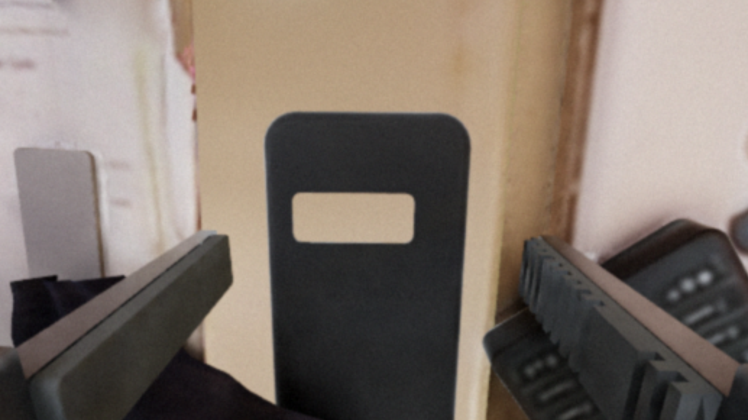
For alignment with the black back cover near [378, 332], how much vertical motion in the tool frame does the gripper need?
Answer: In the tool frame, the up-or-down offset from the tool line to the black back cover near [378, 332] is 2.0 centimetres down.
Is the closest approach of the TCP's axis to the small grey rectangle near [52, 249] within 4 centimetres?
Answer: Nope
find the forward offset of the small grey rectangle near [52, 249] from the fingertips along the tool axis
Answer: Along the gripper's pointing direction, the small grey rectangle near [52, 249] lies ahead of the fingertips by 1.3 centimetres.
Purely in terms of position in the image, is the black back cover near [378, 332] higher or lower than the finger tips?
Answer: The black back cover near [378, 332] is lower in the image.
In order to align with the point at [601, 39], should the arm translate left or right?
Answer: With respect to the fingers, the point at [601, 39] is located on the right.
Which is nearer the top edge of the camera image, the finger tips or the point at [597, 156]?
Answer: The point at [597, 156] is nearer the top of the camera image than the finger tips.
